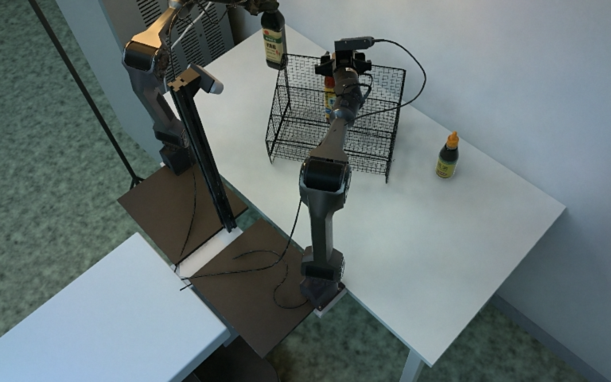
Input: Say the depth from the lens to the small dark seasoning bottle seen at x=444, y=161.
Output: 4.9 ft
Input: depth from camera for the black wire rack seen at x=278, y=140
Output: 5.3 ft
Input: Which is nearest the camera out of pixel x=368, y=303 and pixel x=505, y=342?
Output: Pixel x=368, y=303
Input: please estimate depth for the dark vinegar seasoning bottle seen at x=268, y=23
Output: 5.0 ft
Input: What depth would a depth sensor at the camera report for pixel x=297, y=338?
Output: 6.8 ft
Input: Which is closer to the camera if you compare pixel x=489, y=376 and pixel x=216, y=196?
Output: Pixel x=216, y=196
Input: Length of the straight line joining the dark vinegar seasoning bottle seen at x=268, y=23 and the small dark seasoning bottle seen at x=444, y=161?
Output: 2.1 ft
